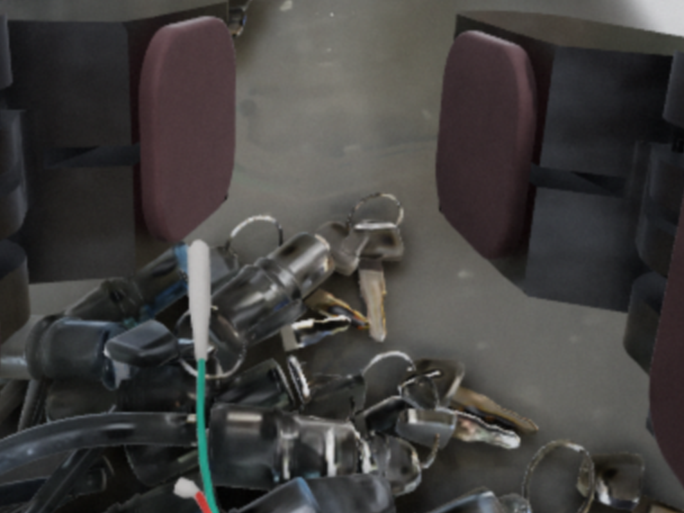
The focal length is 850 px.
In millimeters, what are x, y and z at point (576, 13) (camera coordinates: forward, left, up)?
(404, -112, 116)

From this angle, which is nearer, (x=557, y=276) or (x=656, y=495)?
(x=557, y=276)

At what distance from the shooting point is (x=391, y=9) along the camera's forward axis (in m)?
0.42

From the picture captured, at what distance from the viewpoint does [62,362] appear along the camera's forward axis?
0.29 meters

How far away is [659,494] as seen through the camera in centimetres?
28.2

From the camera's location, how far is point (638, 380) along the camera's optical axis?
0.994 ft

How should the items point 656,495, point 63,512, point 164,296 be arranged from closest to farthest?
point 656,495 < point 63,512 < point 164,296

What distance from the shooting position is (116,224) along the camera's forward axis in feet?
0.36

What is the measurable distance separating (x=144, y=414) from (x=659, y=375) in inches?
8.76

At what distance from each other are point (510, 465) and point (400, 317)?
2.75 inches

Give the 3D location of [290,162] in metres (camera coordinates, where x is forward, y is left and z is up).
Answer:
(0.381, 0.023, 0.042)

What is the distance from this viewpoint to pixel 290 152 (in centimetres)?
38.4

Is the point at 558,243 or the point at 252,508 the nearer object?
the point at 558,243

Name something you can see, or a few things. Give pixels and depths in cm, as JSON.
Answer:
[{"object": "black switch", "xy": [56, 335], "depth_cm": 29.7}, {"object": "black cylindrical component", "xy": [186, 486], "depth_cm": 24.7}]

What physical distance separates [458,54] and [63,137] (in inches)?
2.31

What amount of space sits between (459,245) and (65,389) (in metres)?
0.16

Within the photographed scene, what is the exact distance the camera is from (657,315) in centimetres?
9.5

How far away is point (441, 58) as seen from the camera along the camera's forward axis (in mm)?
401
